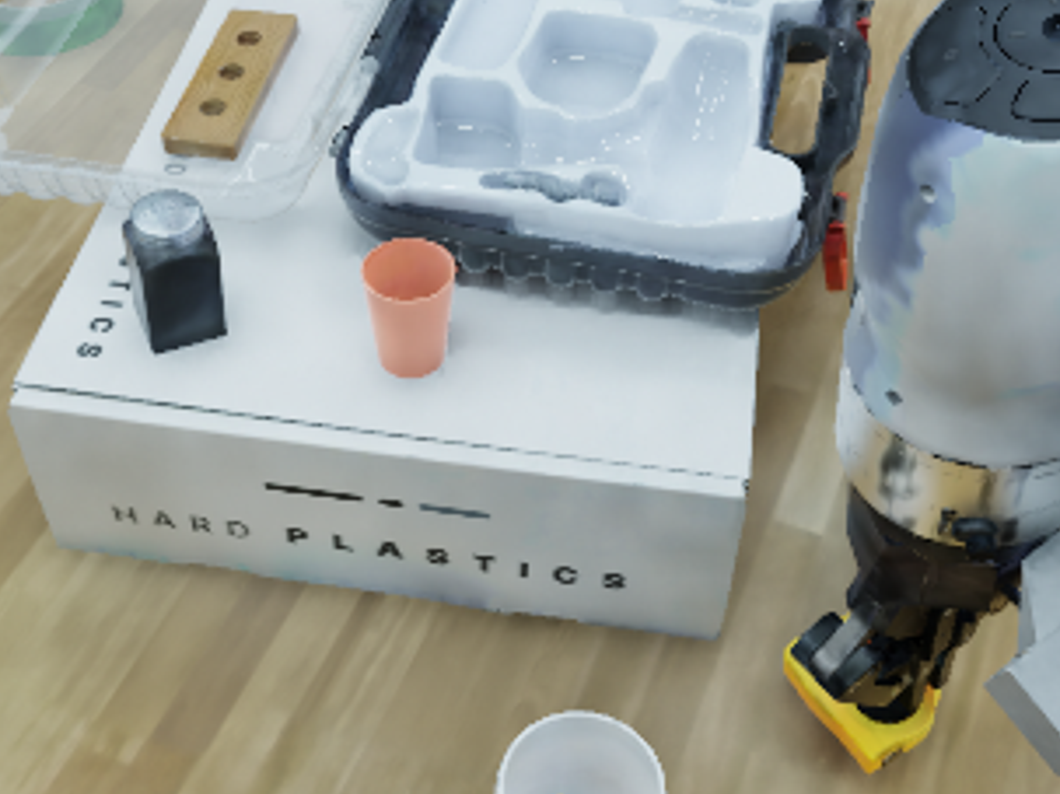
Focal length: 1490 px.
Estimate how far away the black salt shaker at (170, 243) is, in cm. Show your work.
Physical span ~ 7.3 cm
Edges: (161, 188), (187, 345)
Apparent span = sqrt((187 - 161)**2 + (345 - 188)**2) = 159 px
Distance from the camera = focal length * physical span / apparent span = 1490 * 7.3 / 159 = 68.4 cm
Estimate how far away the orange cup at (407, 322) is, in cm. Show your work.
Physical span ~ 6.1 cm
Edges: (407, 237), (407, 376)
Apparent span = 376 - 237 = 139 px
Distance from the camera = focal length * physical span / apparent span = 1490 * 6.1 / 139 = 65.4 cm
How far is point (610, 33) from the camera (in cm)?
77.8
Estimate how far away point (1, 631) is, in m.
0.700
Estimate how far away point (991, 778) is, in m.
0.662
